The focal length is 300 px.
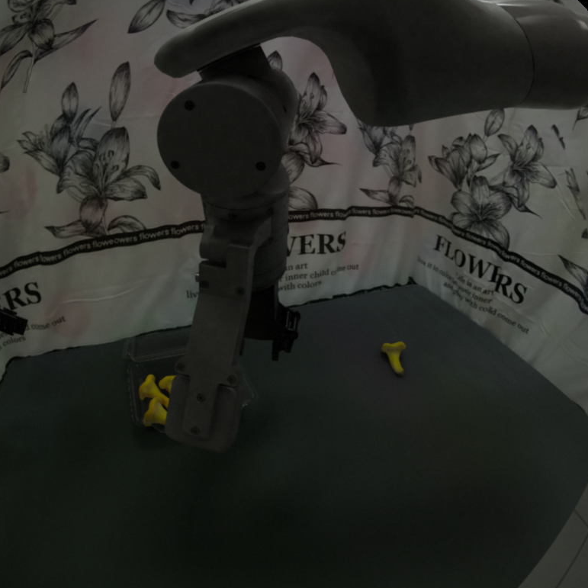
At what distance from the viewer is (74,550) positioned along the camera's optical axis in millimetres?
162

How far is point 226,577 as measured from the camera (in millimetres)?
182

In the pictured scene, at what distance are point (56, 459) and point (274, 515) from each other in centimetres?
28.9

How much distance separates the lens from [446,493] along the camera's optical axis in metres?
0.266

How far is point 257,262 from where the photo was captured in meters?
0.195

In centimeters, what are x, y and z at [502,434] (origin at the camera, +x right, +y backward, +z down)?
(31.7, -33.2, 20.4)

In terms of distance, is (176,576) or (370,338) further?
(370,338)

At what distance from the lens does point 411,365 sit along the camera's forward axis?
46.9 centimetres

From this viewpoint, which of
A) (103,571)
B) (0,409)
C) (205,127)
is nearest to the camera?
(205,127)

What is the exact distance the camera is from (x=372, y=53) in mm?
98

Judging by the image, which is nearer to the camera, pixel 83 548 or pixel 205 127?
pixel 205 127

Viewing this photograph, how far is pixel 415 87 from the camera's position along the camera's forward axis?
4.26 inches

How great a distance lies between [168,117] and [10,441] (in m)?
0.478

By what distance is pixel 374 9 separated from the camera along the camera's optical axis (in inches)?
3.14

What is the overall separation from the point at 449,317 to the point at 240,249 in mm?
599

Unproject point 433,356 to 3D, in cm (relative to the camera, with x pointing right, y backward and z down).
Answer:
(25.5, -49.1, 11.1)

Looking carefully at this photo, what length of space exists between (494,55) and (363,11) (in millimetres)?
74

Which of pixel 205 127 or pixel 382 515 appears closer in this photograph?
pixel 205 127

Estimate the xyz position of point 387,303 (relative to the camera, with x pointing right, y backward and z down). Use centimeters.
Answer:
(21.1, -64.6, 2.1)

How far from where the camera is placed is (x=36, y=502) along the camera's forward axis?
0.191 metres

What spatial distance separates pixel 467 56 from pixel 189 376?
0.227 metres

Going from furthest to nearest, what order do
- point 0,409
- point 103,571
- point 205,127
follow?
point 0,409 → point 103,571 → point 205,127

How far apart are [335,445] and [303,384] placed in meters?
0.113
